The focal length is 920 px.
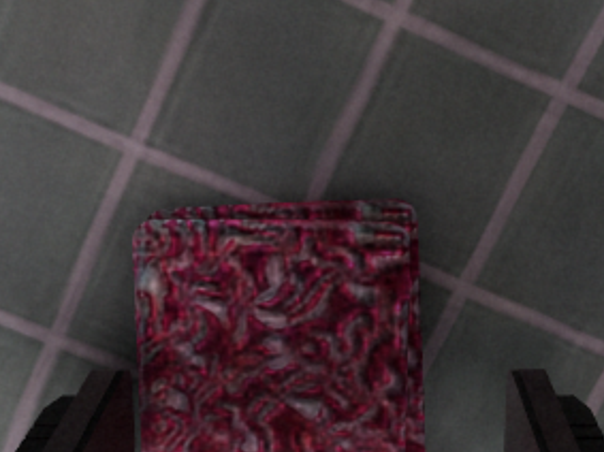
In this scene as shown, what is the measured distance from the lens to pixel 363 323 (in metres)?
0.196

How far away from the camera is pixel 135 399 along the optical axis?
8.34 inches

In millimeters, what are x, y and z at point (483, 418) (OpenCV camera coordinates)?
(41, 43, 210)

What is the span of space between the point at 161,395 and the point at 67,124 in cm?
6.1

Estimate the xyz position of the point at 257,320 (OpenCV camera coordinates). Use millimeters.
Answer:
(-9, 20, 197)

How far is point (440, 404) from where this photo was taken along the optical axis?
0.209 metres

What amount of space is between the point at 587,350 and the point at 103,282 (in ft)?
0.349

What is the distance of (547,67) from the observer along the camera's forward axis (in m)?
0.185

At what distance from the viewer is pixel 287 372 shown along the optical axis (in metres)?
0.201

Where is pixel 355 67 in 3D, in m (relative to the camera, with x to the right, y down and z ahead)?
(0.011, -0.033, 0.187)

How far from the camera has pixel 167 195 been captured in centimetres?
19.6

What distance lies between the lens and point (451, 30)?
18.3 cm

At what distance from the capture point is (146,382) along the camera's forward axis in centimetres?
20.2

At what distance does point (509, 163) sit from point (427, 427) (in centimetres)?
6.3

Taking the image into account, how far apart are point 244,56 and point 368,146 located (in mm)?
32

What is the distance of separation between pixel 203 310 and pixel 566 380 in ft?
0.266

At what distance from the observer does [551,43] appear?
0.183m

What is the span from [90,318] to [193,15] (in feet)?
0.229
